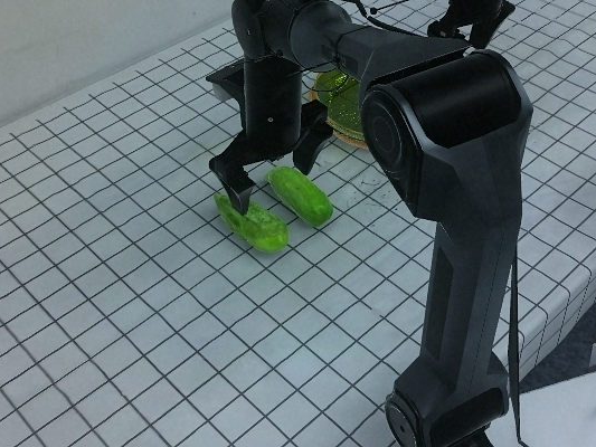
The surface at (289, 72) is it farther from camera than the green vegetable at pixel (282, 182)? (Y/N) N
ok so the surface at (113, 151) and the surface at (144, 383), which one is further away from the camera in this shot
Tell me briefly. The surface at (113, 151) is farther.
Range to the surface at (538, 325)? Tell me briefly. I'd say 90.0 cm.
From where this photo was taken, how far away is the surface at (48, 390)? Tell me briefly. Around 85.1 cm.
